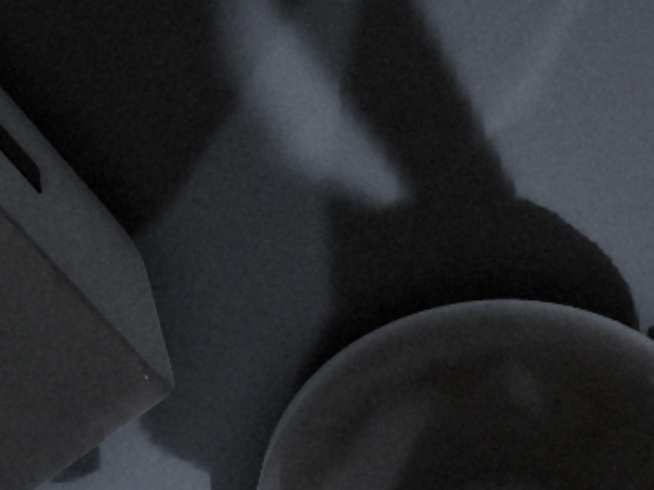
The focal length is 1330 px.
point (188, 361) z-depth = 12.9 cm
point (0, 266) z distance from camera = 9.0 cm
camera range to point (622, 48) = 12.5 cm
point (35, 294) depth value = 9.2 cm
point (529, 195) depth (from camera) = 13.0 cm
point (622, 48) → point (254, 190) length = 3.7 cm
